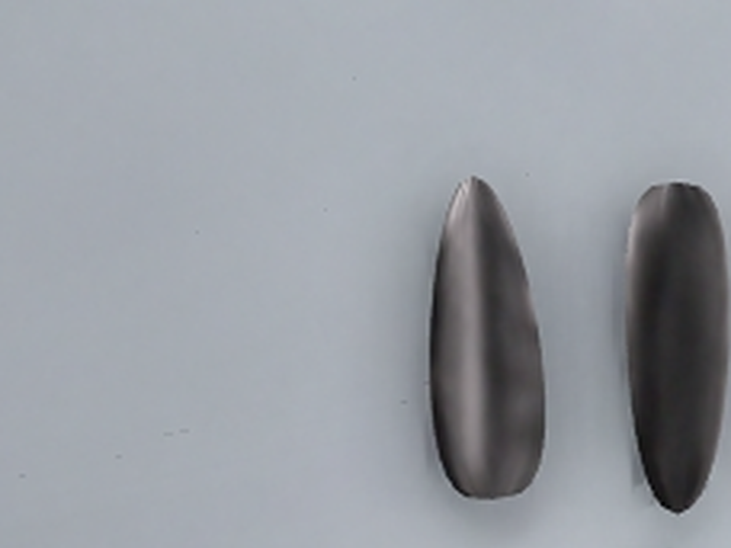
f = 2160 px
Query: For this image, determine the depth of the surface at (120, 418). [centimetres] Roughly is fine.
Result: About 20 centimetres.
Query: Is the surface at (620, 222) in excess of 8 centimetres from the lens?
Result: yes
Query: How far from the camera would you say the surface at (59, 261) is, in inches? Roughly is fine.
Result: About 8 inches.
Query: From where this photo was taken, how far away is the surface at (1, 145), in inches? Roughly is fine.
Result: It's roughly 8 inches from the lens.
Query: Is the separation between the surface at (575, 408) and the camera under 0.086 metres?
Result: no
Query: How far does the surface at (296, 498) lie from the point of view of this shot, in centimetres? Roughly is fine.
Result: I'd say 20 centimetres.
